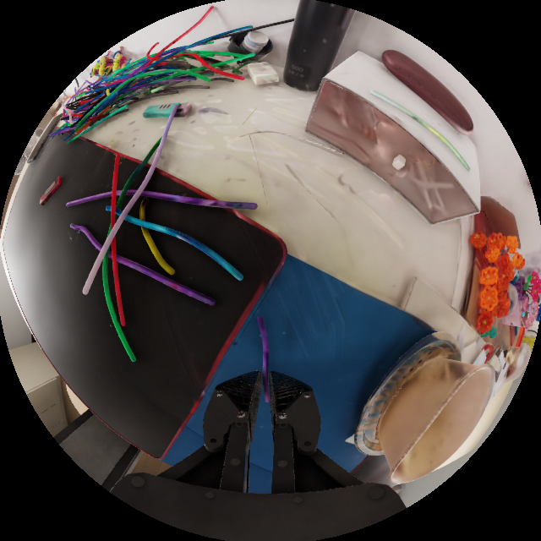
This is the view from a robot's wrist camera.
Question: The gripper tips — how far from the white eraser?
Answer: Something like 398 millimetres.

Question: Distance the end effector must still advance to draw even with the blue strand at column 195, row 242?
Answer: Something like 6 millimetres.

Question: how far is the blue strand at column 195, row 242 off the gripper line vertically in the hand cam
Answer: 118 millimetres up relative to the gripper axis.

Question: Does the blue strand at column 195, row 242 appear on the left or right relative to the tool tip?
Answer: Left, as far as I can tell.

